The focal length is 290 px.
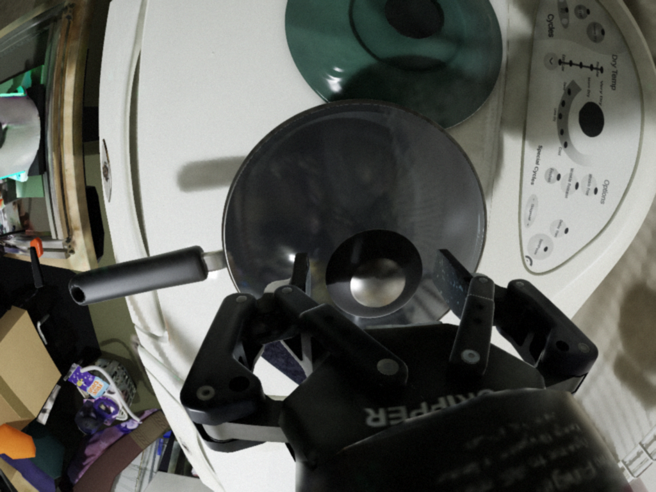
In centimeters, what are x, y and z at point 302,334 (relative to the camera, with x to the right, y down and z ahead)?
(-0.9, 3.2, 10.0)

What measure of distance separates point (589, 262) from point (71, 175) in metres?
0.783

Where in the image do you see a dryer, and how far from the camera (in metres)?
(113, 57), 0.255 metres

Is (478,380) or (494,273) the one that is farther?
(494,273)

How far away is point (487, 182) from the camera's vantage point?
303 millimetres

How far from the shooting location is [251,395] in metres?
0.068

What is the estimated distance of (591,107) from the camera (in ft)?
0.581

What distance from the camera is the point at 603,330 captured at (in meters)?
0.377

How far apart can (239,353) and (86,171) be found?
1.599 m

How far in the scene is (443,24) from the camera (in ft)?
0.723

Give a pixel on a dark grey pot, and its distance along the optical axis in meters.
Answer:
[131,273], 0.186 meters

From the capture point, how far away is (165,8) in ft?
0.686

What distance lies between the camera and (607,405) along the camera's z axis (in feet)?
1.041

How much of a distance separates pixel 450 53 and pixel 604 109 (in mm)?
170

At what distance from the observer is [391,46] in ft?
0.758

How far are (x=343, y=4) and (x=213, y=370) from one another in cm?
30.0

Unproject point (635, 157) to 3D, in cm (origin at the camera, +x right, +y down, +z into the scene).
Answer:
(28.1, -8.1, 14.8)

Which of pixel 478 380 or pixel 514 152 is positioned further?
pixel 514 152

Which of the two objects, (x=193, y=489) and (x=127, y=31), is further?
(x=193, y=489)
